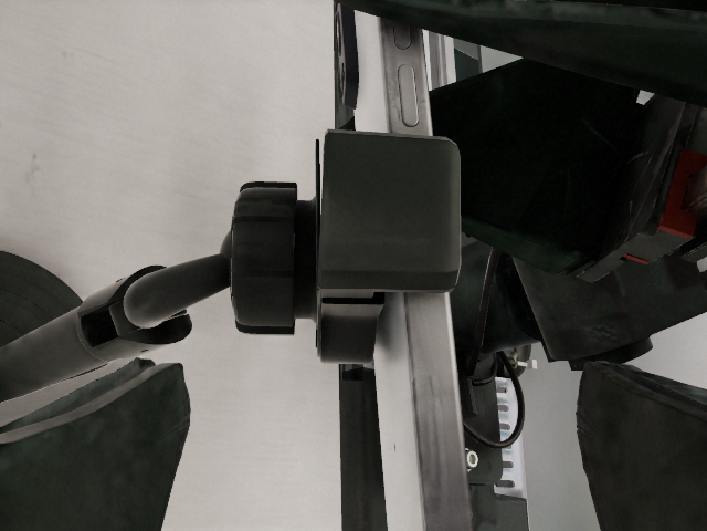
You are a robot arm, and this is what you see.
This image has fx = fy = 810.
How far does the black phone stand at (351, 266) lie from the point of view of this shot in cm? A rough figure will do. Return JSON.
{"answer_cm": 12}
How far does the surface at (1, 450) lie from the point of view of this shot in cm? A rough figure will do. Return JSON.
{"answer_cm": 7}
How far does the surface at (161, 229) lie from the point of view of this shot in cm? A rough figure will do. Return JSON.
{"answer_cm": 38}
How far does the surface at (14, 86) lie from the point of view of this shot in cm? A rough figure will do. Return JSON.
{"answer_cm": 35}
